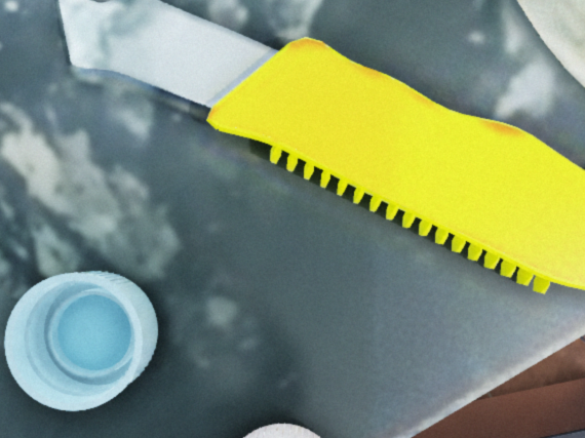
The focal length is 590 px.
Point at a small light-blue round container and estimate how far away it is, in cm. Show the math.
Pixel: (101, 336)
Opposite edges: (35, 285), (124, 388)
Span in the image = √((124 − 35)² + (388 − 285)²) = 136 px
Physical span ≈ 3.1 cm
Distance from the camera = focal length × physical span / span in the image = 590 × 3.1 / 136 = 13.4 cm
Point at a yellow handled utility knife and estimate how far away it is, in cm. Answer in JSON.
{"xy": [431, 173], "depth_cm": 14.1}
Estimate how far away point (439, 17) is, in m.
0.155
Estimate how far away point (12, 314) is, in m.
0.135
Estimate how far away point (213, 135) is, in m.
0.153
